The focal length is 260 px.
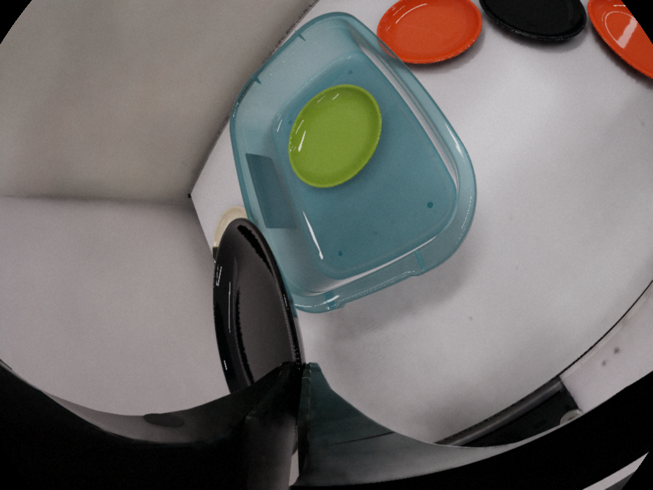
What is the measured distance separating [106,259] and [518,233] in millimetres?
648

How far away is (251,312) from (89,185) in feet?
1.880

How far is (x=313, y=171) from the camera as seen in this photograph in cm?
35.5

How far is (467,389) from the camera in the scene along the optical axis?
23.4 centimetres

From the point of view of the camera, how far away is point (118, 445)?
13 millimetres

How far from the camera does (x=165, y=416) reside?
35mm

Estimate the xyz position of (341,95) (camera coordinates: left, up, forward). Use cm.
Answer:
(-2.1, 20.8, 32.7)

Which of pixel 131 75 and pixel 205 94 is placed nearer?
pixel 131 75

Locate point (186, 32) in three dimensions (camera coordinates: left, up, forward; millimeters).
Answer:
(261, 397, 330)

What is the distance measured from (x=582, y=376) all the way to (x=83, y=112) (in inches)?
32.87

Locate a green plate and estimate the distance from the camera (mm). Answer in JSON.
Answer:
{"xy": [347, 146], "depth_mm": 325}

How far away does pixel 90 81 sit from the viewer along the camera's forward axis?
0.898 feet

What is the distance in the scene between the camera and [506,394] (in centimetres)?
20.7

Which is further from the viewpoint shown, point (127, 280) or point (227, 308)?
point (127, 280)

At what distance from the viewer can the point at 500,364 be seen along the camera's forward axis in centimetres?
21.6

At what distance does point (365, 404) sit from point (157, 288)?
42.7 centimetres

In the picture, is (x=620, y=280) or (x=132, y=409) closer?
(x=620, y=280)

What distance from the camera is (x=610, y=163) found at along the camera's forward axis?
14.5 cm
